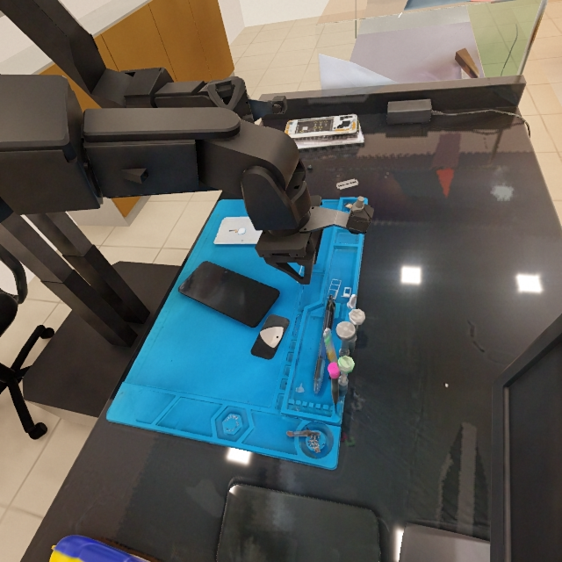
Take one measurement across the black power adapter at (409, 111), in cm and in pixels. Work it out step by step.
Physical size ≈ 10.5 cm
Endpoints: (387, 112), (436, 110)
Apparent size = sqrt((436 - 387)^2 + (112 - 110)^2) = 49 px
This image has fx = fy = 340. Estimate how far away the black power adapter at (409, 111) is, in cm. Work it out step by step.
Distance from the camera = focal length * physical size / apparent size = 340 * 10.5 / 49 = 72.9 cm
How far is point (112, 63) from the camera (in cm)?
179.2
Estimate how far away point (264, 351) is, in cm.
46.9
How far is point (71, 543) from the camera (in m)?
0.34
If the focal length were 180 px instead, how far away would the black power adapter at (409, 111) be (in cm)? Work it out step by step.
Distance from the camera = focal length * physical size / apparent size = 180 * 10.5 / 49 = 38.6 cm
